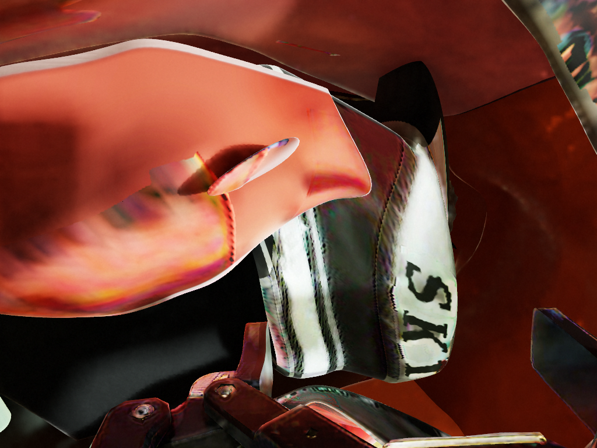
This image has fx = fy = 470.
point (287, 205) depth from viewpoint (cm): 19.6
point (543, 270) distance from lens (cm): 26.4
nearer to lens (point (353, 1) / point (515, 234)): point (353, 1)
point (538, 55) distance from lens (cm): 21.3
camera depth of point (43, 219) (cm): 17.1
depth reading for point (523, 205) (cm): 28.9
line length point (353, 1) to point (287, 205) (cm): 9.1
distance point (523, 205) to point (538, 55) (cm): 10.4
